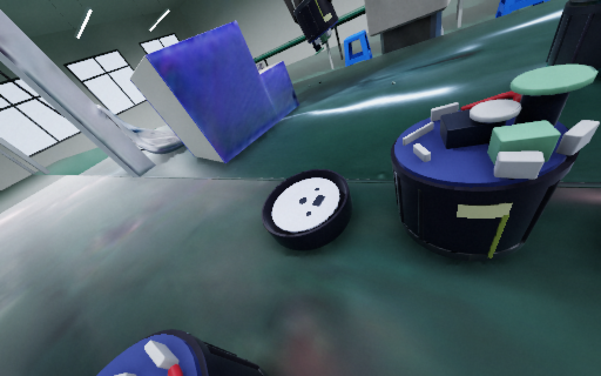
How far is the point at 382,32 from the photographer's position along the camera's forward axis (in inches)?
19.19

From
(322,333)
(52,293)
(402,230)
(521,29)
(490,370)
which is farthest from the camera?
(521,29)

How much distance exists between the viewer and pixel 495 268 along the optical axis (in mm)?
87

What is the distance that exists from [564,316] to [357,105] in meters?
0.268

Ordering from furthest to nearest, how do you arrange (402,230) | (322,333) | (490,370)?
(402,230) → (322,333) → (490,370)

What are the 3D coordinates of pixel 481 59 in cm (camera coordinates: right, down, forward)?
(22.4, -15.9, 24.1)

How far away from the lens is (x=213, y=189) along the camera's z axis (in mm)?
254

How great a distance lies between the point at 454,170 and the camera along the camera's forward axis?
71 millimetres

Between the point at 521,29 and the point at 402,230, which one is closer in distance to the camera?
the point at 402,230

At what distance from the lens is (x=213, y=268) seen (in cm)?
15.2

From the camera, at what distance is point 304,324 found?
9.9 centimetres

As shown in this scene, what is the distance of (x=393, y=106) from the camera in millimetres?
236

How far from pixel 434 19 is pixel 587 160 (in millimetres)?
517

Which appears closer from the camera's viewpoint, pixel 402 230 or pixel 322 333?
pixel 322 333

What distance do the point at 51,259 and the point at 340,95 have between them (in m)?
0.511

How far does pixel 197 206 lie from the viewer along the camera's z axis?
237 millimetres

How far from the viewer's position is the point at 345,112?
0.911 feet

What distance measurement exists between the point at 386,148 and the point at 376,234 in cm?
9.4

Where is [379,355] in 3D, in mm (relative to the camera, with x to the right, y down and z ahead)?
(33, 69, 81)

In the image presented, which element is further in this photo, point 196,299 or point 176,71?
point 176,71

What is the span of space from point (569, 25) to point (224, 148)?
0.349 metres

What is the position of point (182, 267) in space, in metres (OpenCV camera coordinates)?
(-0.100, 0.067, 0.166)

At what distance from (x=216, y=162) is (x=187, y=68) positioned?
13.4 centimetres
